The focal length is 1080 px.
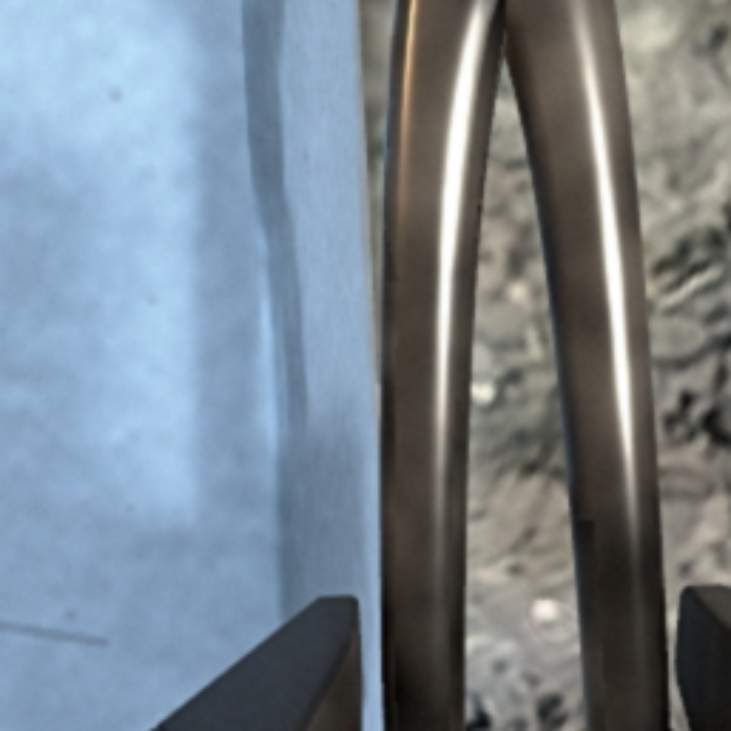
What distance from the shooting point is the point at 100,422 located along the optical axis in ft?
0.524

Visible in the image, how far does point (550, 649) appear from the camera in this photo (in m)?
0.387

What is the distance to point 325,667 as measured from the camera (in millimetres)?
84

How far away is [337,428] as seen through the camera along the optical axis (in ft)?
0.763

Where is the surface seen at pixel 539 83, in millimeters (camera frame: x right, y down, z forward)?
(15, -23, 94)

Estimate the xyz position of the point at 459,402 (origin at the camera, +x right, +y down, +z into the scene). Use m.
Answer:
(0.008, 0.004, 0.097)

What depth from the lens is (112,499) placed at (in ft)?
0.525

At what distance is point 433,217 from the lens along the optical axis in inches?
3.74

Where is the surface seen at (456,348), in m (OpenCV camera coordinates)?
(0.008, -0.001, 0.096)

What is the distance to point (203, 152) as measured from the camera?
0.158 metres

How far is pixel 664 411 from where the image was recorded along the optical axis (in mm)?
354

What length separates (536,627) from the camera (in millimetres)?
375
